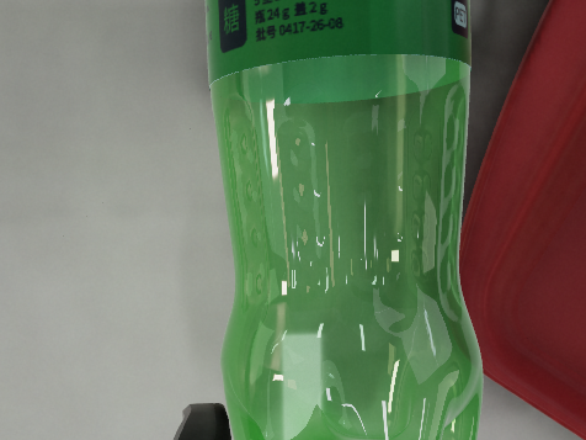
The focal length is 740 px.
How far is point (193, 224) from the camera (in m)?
0.212
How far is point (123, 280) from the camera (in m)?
0.211
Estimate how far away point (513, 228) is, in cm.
20.7
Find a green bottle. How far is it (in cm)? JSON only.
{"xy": [323, 351], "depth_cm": 15.6}
